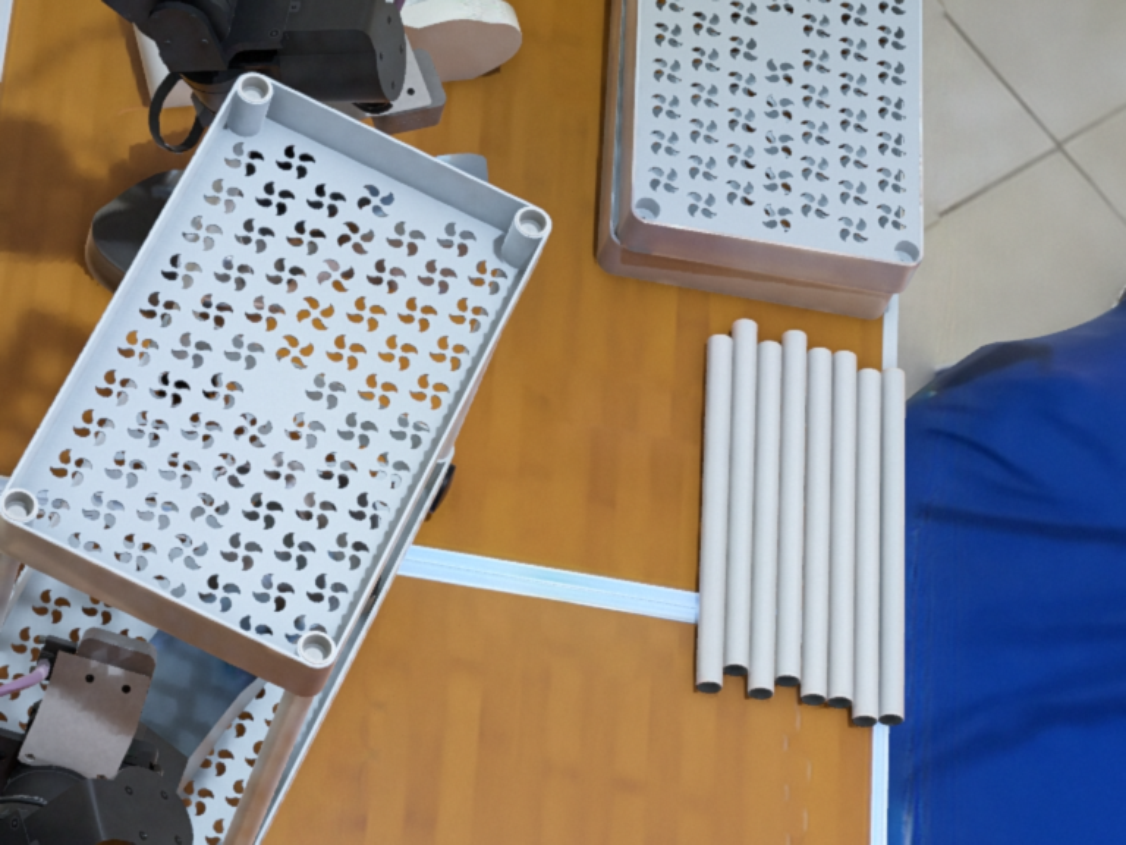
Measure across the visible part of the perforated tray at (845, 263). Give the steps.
Actual size: about 19.9 cm
Edge pixels: (622, 146), (922, 146)
Apparent size = 922 - 622 = 300 px
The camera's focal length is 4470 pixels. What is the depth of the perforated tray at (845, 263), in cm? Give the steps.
Depth = focal length * actual size / apparent size = 4470 * 19.9 / 300 = 296.5 cm
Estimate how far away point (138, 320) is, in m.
2.403
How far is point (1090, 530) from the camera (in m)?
3.343
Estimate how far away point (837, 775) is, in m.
2.708
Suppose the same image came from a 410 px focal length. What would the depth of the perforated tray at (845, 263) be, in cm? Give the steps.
Depth = focal length * actual size / apparent size = 410 * 19.9 / 300 = 27.2 cm
